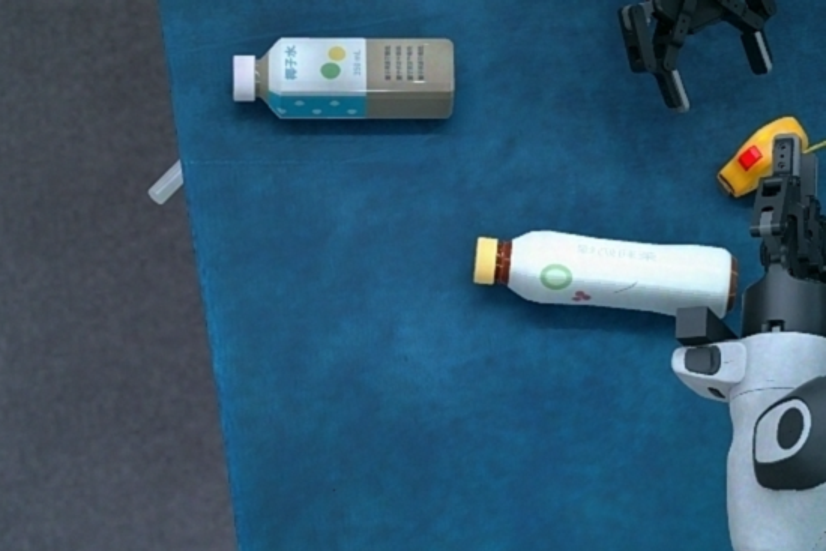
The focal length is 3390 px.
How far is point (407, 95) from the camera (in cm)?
300.2
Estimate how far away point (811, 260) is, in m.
2.660
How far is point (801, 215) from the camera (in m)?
2.658
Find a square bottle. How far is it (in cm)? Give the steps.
Pixel: (350, 71)
Edge pixels: (255, 78), (453, 78)
Apparent span = 453 - 255 = 198 px
Physical span: about 17.6 cm
Depth = focal length * physical span / apparent span = 3390 * 17.6 / 198 = 301.3 cm
